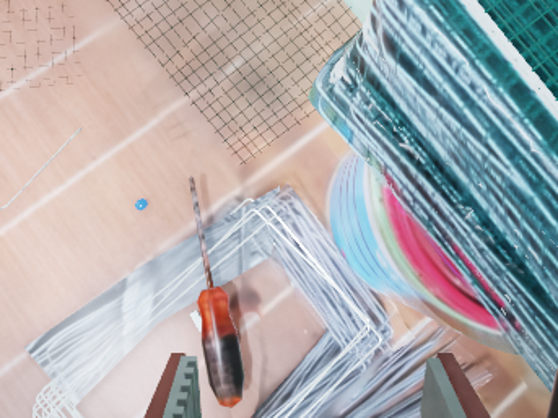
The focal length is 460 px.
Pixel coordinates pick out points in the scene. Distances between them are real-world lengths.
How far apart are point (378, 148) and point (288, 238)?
0.223 metres

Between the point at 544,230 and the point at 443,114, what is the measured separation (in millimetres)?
57

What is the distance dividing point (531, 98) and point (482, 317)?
15.2 cm

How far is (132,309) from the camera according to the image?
0.449m

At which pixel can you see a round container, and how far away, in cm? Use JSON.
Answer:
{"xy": [384, 261], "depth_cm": 28.9}

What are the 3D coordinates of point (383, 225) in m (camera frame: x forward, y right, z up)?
(0.269, 0.062, -0.009)

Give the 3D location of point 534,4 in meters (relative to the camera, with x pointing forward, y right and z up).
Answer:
(0.162, 0.093, 0.074)

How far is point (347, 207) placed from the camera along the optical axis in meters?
0.361

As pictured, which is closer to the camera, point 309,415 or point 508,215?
point 508,215

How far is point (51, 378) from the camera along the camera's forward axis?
17.27 inches

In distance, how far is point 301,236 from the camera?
46.6 cm

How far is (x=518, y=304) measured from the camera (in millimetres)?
240

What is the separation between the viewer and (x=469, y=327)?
26.7 cm

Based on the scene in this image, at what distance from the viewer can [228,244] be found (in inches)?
18.13

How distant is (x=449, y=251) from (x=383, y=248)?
1.48 inches

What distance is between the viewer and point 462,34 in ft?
0.521
